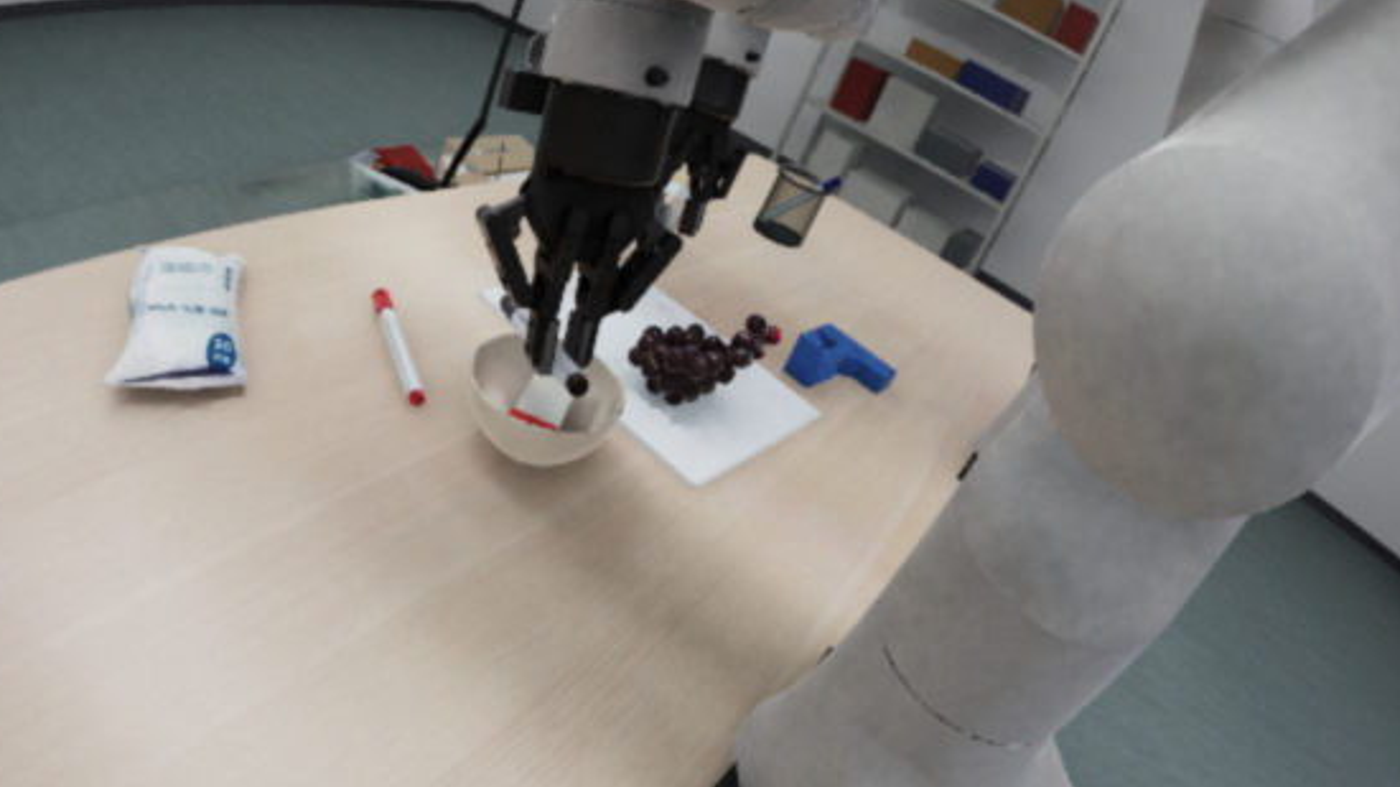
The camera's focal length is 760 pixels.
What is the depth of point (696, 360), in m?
0.61
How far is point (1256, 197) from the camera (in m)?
0.14
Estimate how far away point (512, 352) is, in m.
0.56
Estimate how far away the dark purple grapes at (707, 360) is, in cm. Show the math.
Real size ~ 10.8 cm
Edge pixels: (641, 369), (766, 353)
Apparent size = sqrt((766 - 641)**2 + (369 - 353)**2) = 126 px
Depth = focal length * real size / apparent size = 760 * 10.8 / 126 = 65.1 cm
